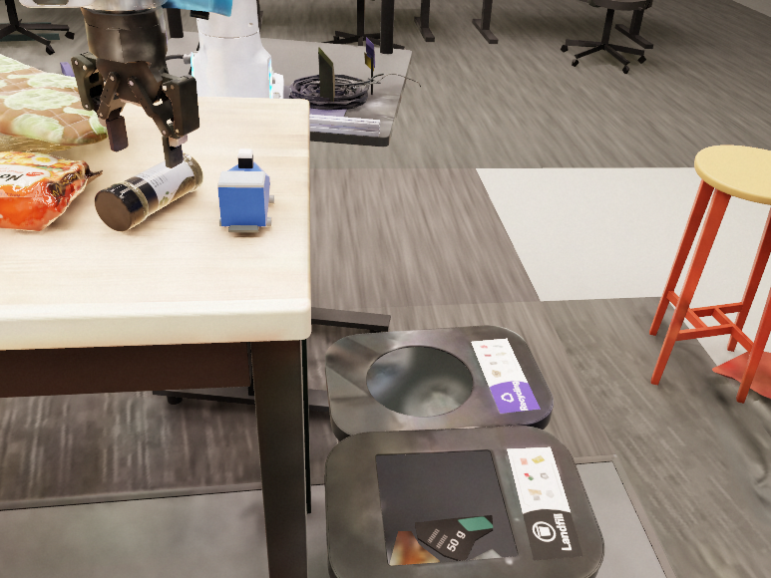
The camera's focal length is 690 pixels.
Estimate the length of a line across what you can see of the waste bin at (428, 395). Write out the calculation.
Actual size ≈ 40.0 cm
Opposite edges: (327, 389), (542, 375)
Size in the image = √((542 − 327)² + (389 − 375)²) = 215 px
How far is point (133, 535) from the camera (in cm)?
156.7
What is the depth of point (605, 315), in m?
2.427
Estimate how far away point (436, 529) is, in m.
1.155
